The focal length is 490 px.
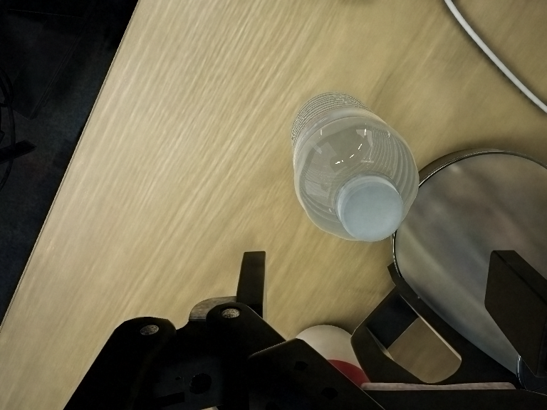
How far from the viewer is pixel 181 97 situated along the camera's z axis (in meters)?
0.386

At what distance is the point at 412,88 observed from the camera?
1.248ft

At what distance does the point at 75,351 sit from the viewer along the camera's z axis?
46.5 cm

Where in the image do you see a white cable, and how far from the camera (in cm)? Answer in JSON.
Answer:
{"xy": [486, 49], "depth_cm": 36.1}

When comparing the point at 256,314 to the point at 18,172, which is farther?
the point at 18,172

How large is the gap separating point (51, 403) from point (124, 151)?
27.2 cm

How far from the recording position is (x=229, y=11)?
36.5 centimetres

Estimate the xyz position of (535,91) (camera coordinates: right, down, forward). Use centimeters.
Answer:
(20.3, -8.8, 37.9)

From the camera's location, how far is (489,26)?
365mm

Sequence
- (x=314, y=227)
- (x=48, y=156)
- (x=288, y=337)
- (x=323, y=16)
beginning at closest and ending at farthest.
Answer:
(x=323, y=16) → (x=314, y=227) → (x=288, y=337) → (x=48, y=156)

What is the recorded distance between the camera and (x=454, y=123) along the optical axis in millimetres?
388

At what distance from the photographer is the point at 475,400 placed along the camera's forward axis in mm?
90

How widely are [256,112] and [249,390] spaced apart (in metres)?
0.311

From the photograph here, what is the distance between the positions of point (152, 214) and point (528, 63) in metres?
0.322

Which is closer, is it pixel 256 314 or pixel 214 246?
pixel 256 314

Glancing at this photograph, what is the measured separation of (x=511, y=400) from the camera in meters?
0.090

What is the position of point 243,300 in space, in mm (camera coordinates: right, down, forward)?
(-8, 25, 128)

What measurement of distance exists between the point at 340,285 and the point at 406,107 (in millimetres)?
164
